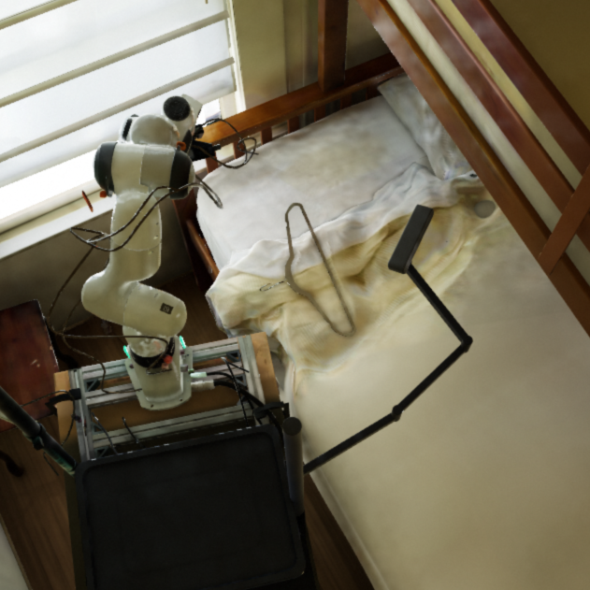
Input: How far is the clothes hanger @ (x=288, y=275) from where the picture was taken? Answer in a sentence.
Output: The depth is 7.7 feet.
Input: What distance separates pixel (x=126, y=40) from the camera? Tell me briefly.
Output: Depth: 7.1 feet.
Input: How far off is the black rectangular tray @ (x=245, y=516) from whoever took this picture? Tell me briefly.
Output: Maybe 6.2 feet.
Input: Give me the range from the camera to pixel (x=578, y=554). Tell me briefly.
Output: Looks like 6.6 feet.
Input: Say whether pixel (x=366, y=312) is located less than 6 feet from the camera that shot this. Reply YES or NO.
Output: NO
Input: Compute the depth of pixel (x=336, y=371) in camera coordinates. Answer in a sentence.
Output: Pixel (x=336, y=371) sits about 7.6 feet away.
Input: So how far is the black rectangular tray @ (x=245, y=516) from pixel (x=313, y=190)? Answer in a sentence.
Output: I get 3.6 feet.
Input: What's the camera's distance to pixel (x=525, y=536)? Tell me briefly.
Output: 6.6 feet or so.
